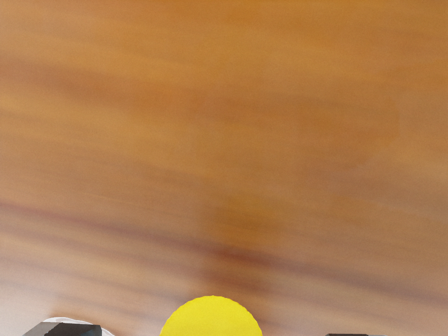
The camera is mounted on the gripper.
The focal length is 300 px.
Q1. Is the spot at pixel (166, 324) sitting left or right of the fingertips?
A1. left

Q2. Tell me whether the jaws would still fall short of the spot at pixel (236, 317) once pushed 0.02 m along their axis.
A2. no

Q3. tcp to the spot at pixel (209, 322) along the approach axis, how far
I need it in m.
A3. approximately 0.007 m

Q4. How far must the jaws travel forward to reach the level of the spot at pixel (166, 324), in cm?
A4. approximately 0.6 cm

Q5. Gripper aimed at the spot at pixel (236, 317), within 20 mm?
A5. yes

